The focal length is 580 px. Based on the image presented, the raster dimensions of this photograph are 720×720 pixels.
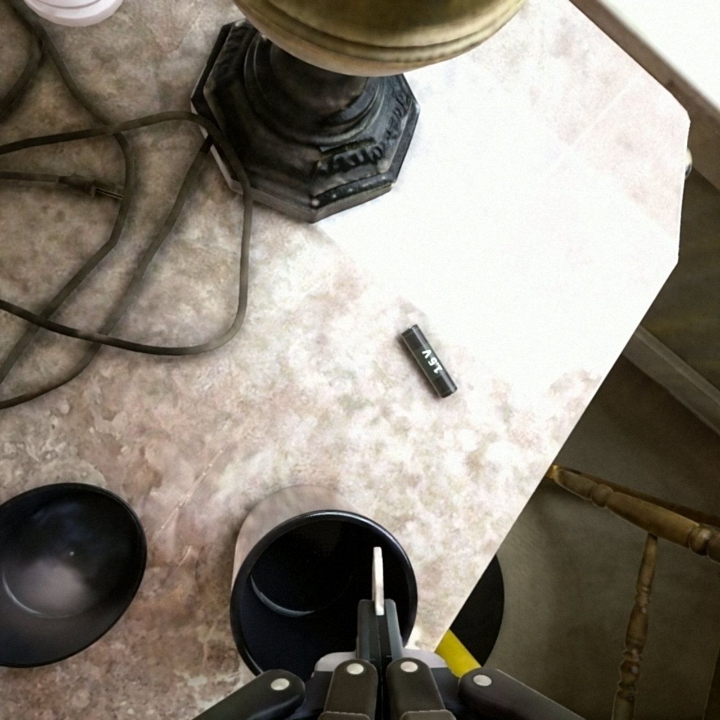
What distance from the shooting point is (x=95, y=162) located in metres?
0.34

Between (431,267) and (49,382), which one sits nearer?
(49,382)

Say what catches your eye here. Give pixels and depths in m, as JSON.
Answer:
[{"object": "small battery", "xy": [417, 349], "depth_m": 0.358}, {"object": "wooden chair", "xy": [635, 504], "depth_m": 0.757}, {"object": "dark brown cable", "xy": [112, 189], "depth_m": 0.329}]

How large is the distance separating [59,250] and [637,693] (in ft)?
3.69

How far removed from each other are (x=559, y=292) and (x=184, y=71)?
0.916 ft

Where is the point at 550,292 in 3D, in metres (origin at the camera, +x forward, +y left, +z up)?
(0.393, -0.130, 0.046)

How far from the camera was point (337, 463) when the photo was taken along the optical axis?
35.5cm

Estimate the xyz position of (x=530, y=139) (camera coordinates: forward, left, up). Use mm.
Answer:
(398, -117, 152)

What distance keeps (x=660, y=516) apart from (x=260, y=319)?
0.61 meters

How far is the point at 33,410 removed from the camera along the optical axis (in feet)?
1.05

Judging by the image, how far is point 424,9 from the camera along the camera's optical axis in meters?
0.18

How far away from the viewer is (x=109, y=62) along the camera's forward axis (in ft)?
1.12

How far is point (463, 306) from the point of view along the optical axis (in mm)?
379

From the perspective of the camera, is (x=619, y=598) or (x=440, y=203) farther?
(x=619, y=598)

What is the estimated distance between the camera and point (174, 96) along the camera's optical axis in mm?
349

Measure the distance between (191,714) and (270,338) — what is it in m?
0.22

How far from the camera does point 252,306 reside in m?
0.35

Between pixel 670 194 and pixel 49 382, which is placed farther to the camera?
pixel 670 194
